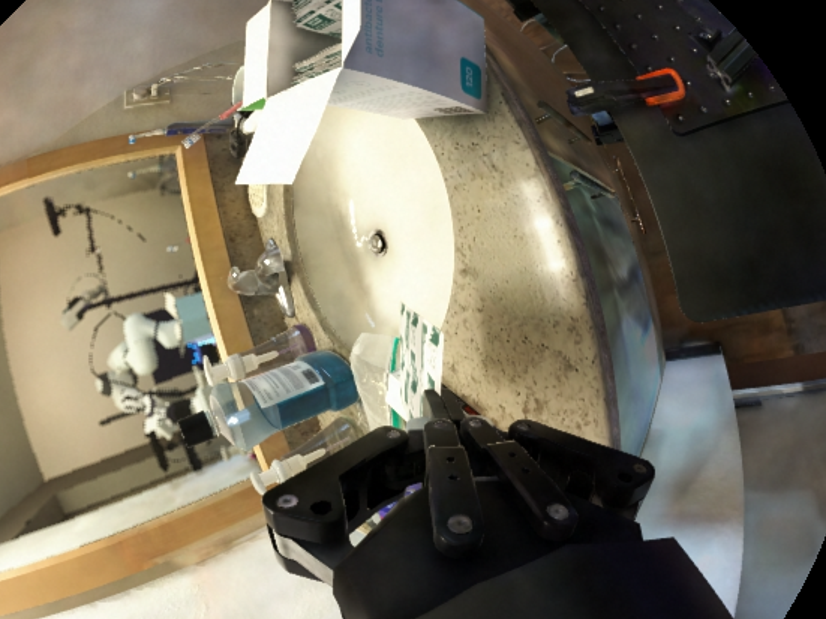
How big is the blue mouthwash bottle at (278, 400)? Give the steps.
Actual size ≈ 21.6 cm
Opposite edges: (210, 425), (353, 374)
Apparent size = sqrt((353 - 210)^2 + (425 - 374)^2) = 152 px
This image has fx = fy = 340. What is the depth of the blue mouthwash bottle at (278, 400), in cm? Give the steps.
Depth = focal length * actual size / apparent size = 340 * 21.6 / 152 = 48.3 cm
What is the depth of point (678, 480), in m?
0.311
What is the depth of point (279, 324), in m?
0.657
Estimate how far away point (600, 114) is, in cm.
20.4
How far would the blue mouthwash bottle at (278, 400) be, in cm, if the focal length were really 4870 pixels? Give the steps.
Depth = focal length * actual size / apparent size = 4870 * 21.6 / 152 = 692.1 cm
